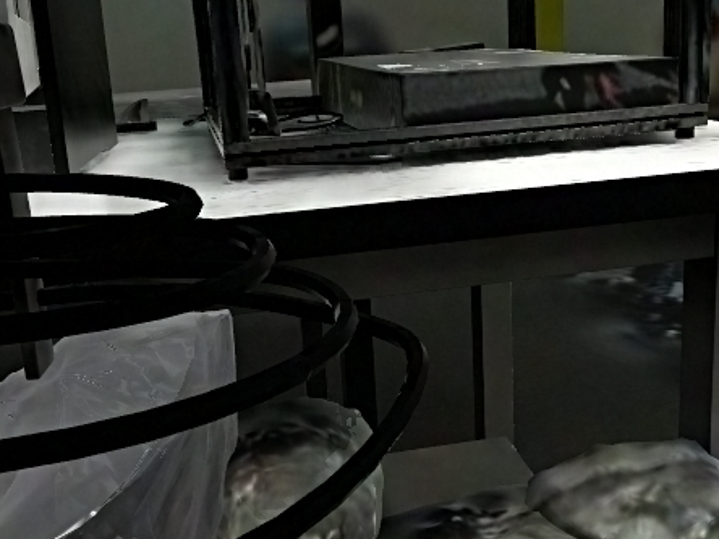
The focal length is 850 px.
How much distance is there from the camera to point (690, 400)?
78.1 cm

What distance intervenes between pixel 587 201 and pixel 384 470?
19.80 inches

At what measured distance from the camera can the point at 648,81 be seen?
27.58 inches

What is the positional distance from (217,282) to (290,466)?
1.355ft

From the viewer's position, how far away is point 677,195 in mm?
588

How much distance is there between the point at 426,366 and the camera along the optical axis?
0.249 meters

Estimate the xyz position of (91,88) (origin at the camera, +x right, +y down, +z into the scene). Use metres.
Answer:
(-0.259, -0.176, 0.818)

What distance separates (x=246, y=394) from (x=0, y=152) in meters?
0.139

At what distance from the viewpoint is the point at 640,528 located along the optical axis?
26.66 inches

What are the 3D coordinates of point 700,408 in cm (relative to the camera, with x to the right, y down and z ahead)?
(30.4, 12.3, 76.7)

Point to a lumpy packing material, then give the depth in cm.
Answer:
(608, 530), 68.2 cm

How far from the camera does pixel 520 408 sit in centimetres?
215.0

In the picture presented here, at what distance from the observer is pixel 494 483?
0.938 m

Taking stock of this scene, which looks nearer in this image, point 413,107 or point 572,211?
point 572,211

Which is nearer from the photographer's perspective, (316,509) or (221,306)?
(316,509)

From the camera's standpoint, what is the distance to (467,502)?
2.475 feet

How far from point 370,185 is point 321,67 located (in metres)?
0.421
